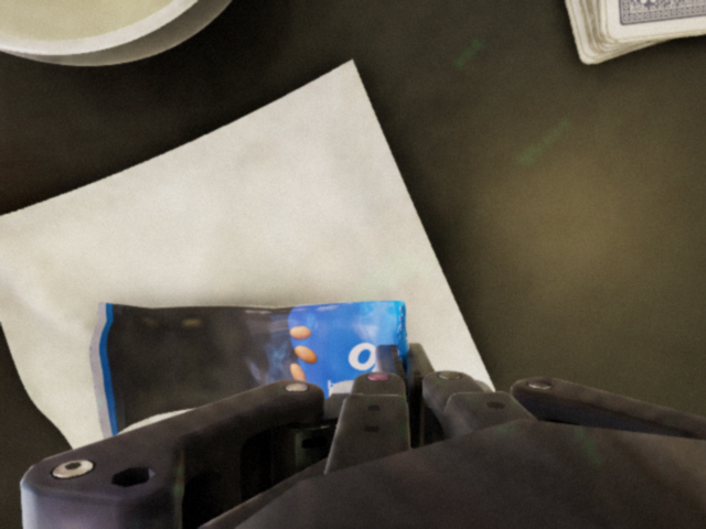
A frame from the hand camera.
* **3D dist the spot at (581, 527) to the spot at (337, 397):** 0.107 meters
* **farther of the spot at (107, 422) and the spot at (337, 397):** The spot at (107, 422)
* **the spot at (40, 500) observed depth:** 0.077 meters
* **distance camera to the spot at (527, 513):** 0.027 meters
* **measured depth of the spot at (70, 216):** 0.205 meters
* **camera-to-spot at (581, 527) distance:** 0.025 meters
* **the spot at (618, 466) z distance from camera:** 0.031 meters
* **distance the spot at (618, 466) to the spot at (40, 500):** 0.077 meters
